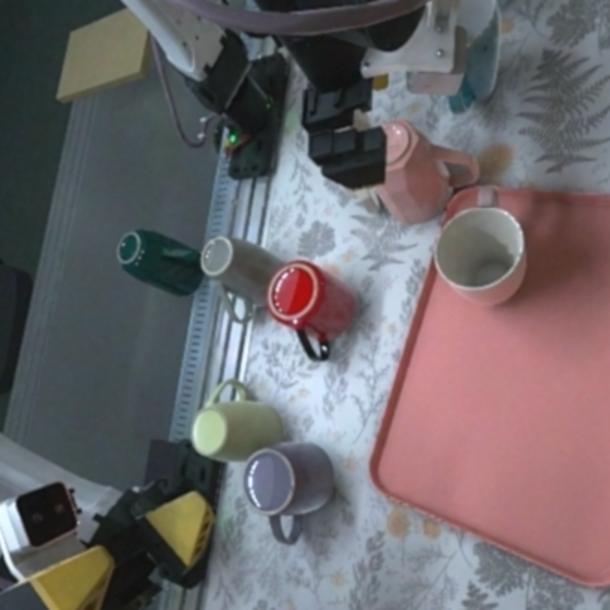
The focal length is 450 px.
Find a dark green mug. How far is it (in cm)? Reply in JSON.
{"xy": [177, 271], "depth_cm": 67.2}
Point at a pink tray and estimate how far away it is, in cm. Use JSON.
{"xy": [544, 405], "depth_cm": 46.4}
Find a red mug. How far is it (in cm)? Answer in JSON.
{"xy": [310, 287], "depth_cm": 52.3}
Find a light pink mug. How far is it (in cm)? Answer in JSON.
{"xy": [492, 277], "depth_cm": 49.7}
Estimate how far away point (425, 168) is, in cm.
47.7
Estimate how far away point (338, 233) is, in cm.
61.5
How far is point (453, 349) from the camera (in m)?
0.516
